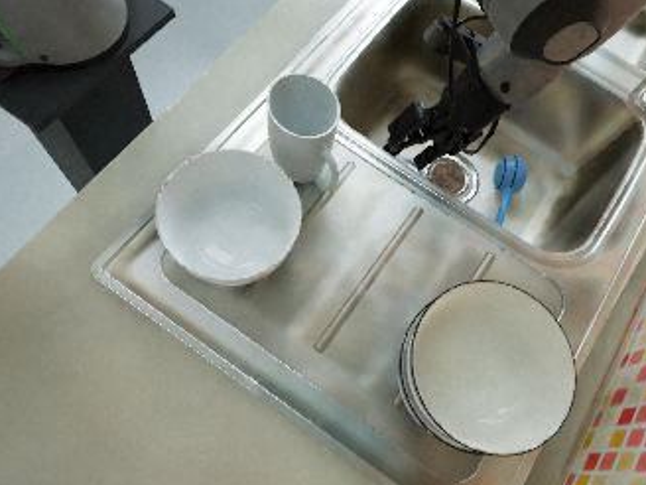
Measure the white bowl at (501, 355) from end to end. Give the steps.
Physical span: about 15.3 cm
Endpoints: (415, 329), (571, 407)
Span in pixels = sqrt((571 - 415)^2 + (407 - 329)^2) = 174 px
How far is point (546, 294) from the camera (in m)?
0.59
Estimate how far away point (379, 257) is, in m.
0.57
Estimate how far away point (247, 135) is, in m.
0.60
